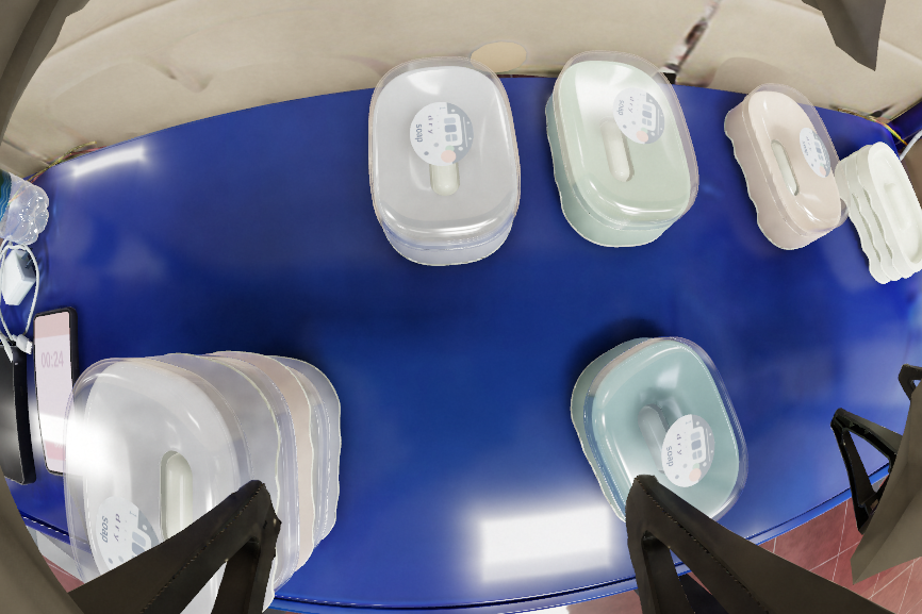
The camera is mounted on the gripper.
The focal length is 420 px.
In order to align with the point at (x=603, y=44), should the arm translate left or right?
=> right
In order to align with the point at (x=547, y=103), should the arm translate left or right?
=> right
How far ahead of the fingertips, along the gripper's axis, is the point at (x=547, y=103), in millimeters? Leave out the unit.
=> 255
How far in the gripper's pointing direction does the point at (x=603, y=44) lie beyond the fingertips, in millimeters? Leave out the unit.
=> 265
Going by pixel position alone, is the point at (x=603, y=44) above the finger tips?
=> yes
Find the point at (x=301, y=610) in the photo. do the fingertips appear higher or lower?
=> higher
